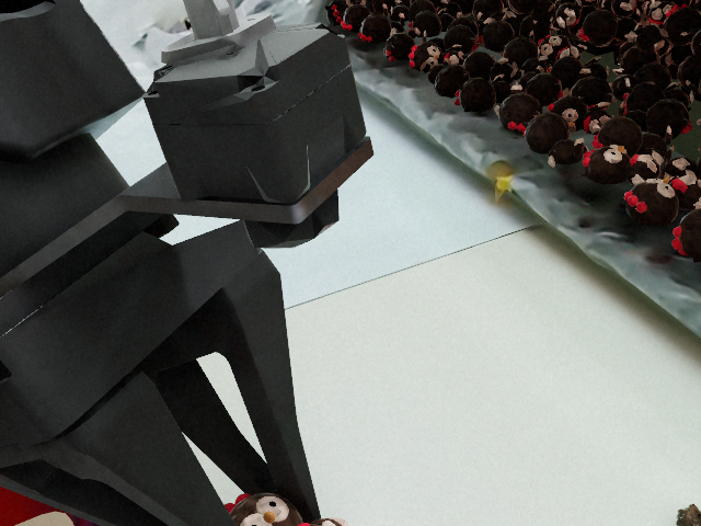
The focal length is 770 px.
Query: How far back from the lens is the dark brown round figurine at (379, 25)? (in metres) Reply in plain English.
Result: The camera sees the dark brown round figurine at (379, 25) at a depth of 0.548 m.
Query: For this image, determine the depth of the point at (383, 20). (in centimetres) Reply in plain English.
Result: The range from the camera to the point at (383, 20) is 55.0 cm.
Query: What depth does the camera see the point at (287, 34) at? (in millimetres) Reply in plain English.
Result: In this image, the depth of the point at (287, 34) is roughly 123 mm.
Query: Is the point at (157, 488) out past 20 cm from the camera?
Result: no
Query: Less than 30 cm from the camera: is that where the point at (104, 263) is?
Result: yes
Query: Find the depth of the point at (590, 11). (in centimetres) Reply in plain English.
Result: The camera is separated from the point at (590, 11) by 51.3 cm.
